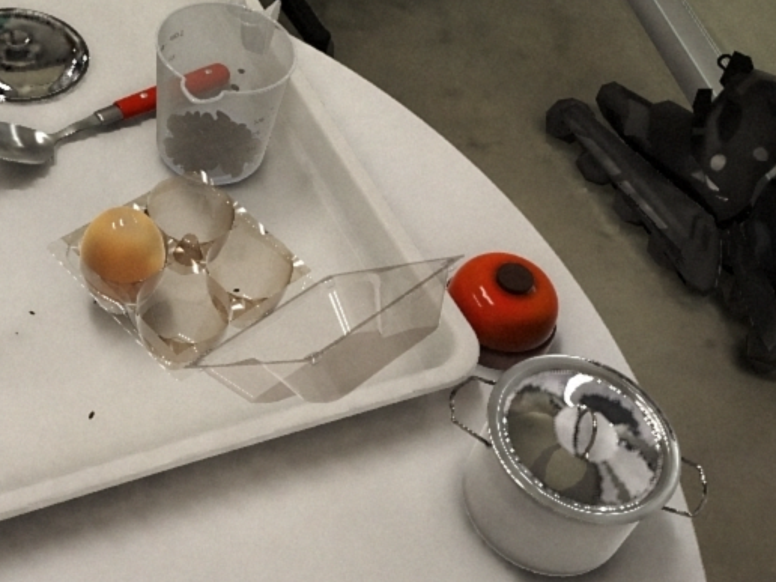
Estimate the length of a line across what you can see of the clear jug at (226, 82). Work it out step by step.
Physical size ~ 10.8 cm
Endpoints: (225, 1), (228, 183)
Apparent size = sqrt((228 - 225)**2 + (183 - 1)**2) = 182 px
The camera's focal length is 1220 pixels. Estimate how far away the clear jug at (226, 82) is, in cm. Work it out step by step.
Depth = focal length * physical size / apparent size = 1220 * 10.8 / 182 = 72.4 cm
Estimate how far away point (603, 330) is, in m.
0.74
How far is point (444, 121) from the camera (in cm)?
194.5
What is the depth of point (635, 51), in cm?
215.8
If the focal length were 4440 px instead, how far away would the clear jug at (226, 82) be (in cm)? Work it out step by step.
Depth = focal length * physical size / apparent size = 4440 * 10.8 / 182 = 263.5 cm
